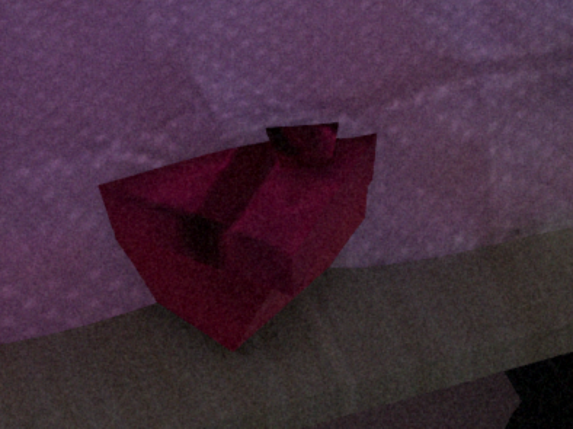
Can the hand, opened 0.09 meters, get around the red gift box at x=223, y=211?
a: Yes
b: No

b

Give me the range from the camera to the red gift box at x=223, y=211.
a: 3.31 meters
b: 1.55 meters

b

